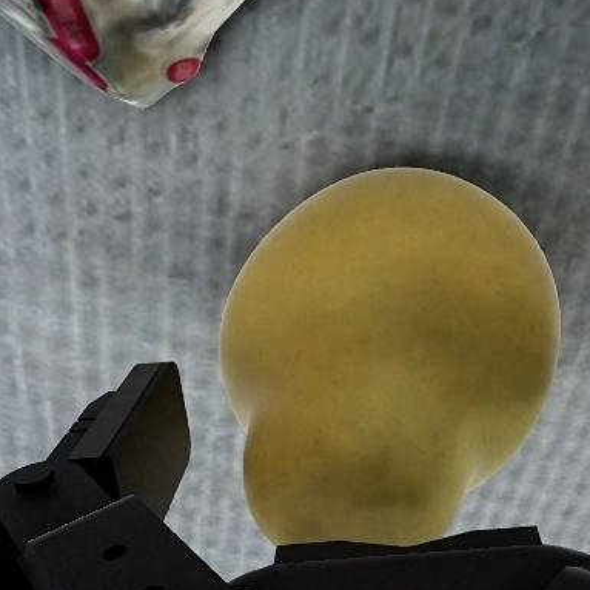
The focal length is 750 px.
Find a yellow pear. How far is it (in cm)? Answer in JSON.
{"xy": [393, 316], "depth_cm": 13.4}
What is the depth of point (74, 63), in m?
0.144
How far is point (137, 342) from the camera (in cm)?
20.6
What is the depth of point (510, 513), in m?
0.253
